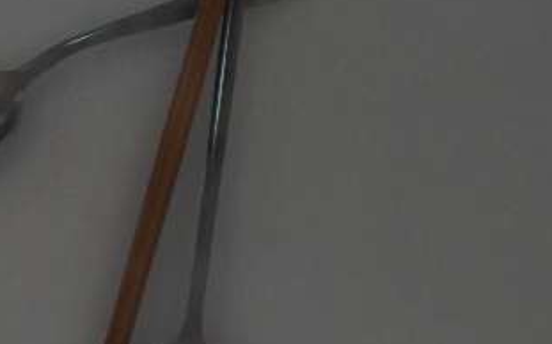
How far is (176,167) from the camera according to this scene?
15.4cm

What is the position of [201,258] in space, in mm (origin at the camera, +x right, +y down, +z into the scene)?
(-20, 23, 141)

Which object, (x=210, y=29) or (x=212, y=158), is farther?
(x=210, y=29)

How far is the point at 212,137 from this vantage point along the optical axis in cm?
16.0

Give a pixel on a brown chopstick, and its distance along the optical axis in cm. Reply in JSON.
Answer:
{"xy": [137, 265], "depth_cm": 13.9}

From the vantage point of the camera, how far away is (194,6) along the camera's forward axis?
0.617 ft

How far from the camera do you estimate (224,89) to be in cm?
17.0

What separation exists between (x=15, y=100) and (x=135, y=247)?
5.9cm

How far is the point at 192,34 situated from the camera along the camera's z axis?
0.574 feet

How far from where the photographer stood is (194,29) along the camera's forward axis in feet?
0.58

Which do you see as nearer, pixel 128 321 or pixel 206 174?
pixel 128 321

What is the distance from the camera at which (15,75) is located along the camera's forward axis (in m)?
0.16

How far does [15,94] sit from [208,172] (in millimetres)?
61

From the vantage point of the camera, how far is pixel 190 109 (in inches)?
6.41

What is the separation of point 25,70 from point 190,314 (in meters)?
0.09

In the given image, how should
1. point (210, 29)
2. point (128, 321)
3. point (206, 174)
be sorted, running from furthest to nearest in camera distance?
1. point (210, 29)
2. point (206, 174)
3. point (128, 321)

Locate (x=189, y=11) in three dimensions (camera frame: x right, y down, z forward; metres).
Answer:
(-0.030, -0.054, 0.186)
